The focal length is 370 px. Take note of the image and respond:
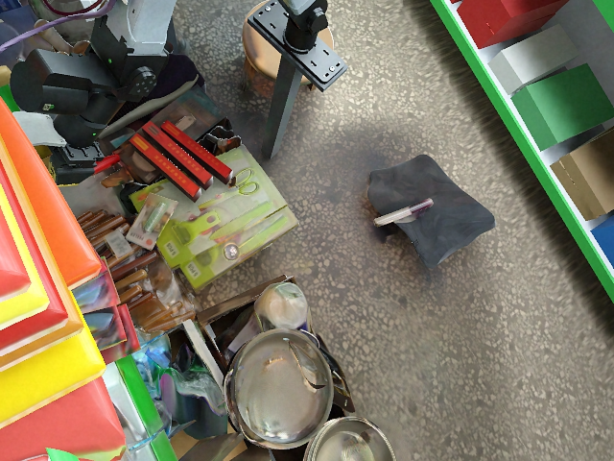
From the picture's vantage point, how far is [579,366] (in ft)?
4.360

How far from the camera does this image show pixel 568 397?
129.3 centimetres

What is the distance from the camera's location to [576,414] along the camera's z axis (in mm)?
1285

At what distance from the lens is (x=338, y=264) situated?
1220mm

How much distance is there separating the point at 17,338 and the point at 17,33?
981 mm

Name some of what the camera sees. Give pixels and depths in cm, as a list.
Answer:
- long red box [173,169]: 89.4 cm
- green kitchen tool pack [215,215]: 94.1 cm

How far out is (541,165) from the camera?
4.183ft

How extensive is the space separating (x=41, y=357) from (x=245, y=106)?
1.106 metres

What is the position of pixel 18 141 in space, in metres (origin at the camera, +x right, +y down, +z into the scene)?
(-0.254, -0.078, 0.324)

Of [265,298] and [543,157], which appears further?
[543,157]

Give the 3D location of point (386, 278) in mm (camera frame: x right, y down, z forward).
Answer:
(268, 161, 1246)

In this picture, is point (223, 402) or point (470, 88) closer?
point (223, 402)

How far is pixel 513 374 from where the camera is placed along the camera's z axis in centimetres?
126.8

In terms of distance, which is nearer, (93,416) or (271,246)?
(93,416)

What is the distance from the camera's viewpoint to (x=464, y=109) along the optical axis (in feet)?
4.825

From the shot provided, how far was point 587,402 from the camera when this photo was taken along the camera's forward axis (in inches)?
51.34

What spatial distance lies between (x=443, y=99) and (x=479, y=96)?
167 mm

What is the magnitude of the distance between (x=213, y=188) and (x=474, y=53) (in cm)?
105.8
